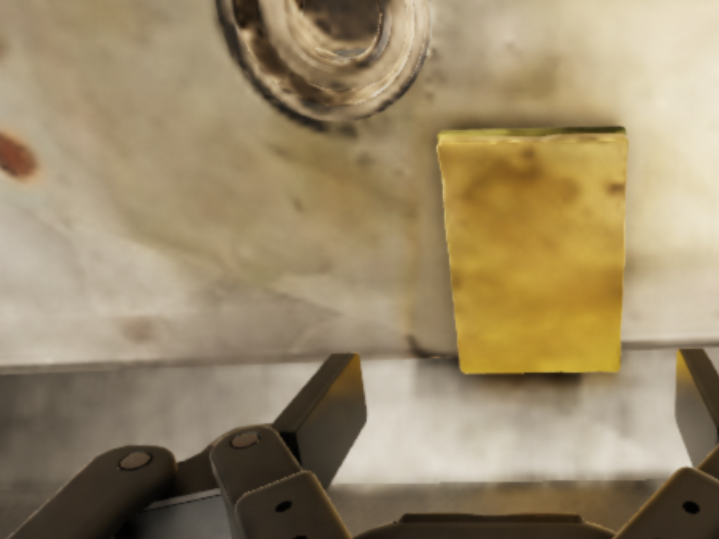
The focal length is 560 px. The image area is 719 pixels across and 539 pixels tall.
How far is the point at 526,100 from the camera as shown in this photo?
0.202 metres

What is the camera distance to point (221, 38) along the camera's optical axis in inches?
9.17

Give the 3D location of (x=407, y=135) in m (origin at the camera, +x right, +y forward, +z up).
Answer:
(0.022, 0.224, 0.053)

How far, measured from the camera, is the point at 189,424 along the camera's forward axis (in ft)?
0.989

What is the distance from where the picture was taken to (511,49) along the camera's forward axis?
196 mm

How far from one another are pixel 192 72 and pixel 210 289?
0.311 ft

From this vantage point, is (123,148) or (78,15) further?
(123,148)

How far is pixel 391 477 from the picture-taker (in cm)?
25.9

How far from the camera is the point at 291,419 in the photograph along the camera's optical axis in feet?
0.429

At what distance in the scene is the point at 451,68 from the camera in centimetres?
20.7

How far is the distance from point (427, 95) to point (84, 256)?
17.2 cm

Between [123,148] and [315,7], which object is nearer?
[315,7]

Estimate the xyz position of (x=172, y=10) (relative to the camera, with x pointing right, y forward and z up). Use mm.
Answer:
(-61, 234, 96)

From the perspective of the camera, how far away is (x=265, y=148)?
0.246m

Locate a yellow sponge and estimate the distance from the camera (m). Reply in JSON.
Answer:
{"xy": [549, 292], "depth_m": 0.213}

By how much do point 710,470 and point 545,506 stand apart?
157 mm

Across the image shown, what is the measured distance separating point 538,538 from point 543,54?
169 millimetres
